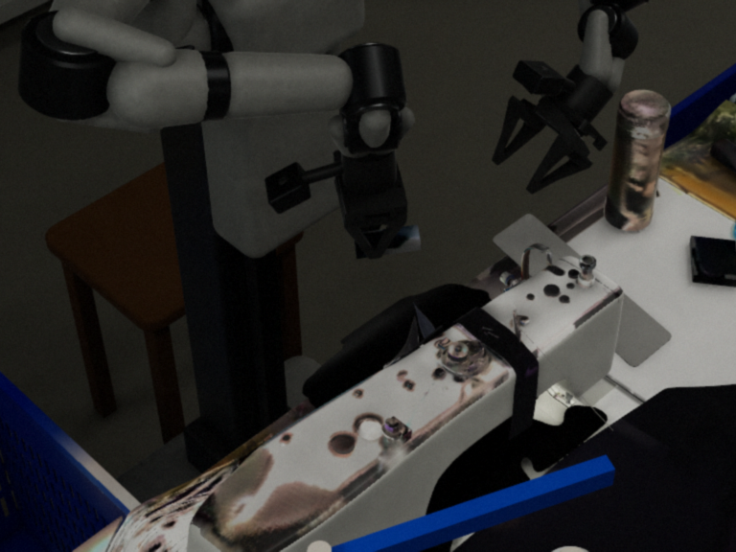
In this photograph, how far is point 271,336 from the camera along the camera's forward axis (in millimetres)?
2159

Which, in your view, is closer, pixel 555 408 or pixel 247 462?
pixel 247 462

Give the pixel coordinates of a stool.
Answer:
(144, 263)

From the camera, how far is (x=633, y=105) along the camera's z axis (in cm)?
183.7

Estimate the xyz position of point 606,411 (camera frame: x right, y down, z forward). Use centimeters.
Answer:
(28.4, 16.2, 172.9)

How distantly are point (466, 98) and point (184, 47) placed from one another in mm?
1881

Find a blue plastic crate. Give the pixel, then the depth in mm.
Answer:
[2, 402], 2218 mm

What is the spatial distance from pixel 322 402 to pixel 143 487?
736mm

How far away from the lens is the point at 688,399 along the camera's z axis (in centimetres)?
173.2

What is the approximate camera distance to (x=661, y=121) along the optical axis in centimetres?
182.1

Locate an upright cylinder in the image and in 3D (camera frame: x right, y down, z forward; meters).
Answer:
(630, 183), at (0.342, -0.121, 1.891)

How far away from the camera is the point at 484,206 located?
310.7cm

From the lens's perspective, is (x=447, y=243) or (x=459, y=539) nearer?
(x=459, y=539)

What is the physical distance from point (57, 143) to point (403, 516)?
200.1cm

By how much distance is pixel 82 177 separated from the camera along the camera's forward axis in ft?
10.468

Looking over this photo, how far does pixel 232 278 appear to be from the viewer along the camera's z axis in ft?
6.576

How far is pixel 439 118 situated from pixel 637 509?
5.987 ft

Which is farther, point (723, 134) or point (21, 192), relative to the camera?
point (21, 192)

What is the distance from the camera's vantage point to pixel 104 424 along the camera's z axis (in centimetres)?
269.4

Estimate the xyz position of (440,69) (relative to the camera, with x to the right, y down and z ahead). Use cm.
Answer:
(17.2, -49.2, 345.4)
